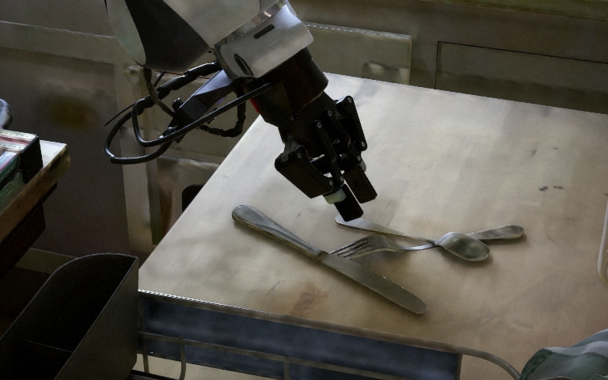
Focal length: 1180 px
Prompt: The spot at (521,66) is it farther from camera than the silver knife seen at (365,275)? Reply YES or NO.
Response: YES.

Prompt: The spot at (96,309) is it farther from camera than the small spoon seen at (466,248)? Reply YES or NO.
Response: NO.

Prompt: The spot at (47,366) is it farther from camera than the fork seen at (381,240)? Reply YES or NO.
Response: NO.

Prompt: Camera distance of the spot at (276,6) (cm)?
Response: 110.0 cm.

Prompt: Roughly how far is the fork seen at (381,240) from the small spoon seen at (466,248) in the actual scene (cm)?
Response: 8.2 cm.

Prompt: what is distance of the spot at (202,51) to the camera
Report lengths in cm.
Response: 100.3 cm.

